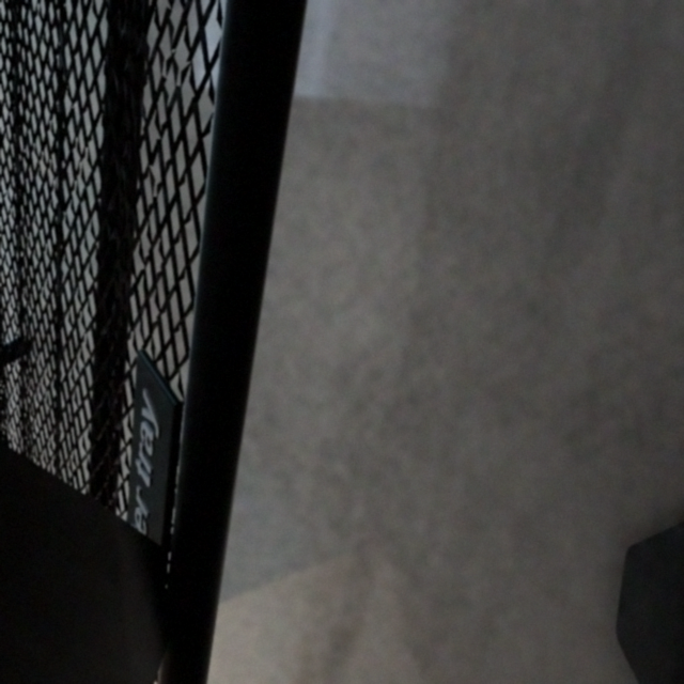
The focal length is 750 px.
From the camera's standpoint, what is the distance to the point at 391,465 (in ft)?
0.416

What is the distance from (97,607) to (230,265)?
2.9cm

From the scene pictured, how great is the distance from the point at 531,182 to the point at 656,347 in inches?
1.04

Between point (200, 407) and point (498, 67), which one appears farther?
point (498, 67)

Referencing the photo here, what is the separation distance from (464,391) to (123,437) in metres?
0.048

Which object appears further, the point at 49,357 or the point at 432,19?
the point at 49,357

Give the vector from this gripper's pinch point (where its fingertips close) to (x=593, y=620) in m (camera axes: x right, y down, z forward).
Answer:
(0.026, 0.008, 0.012)

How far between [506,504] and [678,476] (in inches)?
1.10

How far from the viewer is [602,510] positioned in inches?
3.56

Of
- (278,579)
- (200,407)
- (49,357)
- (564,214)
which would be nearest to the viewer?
(200,407)

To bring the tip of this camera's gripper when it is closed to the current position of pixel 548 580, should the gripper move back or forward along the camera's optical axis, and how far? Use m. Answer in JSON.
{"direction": "forward", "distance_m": 0.018}

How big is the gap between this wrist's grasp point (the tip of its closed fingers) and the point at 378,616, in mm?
59

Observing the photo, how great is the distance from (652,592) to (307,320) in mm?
86

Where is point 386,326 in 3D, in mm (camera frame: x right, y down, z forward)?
(7, -3, 124)

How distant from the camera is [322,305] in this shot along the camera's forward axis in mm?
140

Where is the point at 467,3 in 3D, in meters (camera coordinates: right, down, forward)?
(0.017, -0.045, 0.100)

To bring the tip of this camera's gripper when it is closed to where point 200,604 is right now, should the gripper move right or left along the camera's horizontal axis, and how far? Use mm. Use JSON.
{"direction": "left", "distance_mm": 21}

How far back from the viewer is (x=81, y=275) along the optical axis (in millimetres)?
106

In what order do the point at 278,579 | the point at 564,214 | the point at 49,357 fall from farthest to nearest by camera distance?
1. the point at 278,579
2. the point at 49,357
3. the point at 564,214

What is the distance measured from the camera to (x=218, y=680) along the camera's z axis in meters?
0.210

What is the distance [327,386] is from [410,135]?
0.051 m

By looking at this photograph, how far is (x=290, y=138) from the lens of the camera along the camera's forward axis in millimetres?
143

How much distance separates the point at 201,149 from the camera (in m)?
0.067

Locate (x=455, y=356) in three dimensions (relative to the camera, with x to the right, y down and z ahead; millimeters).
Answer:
(17, 2, 110)

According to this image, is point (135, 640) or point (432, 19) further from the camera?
point (432, 19)

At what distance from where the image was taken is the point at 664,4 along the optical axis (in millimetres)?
77

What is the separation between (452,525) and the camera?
115mm
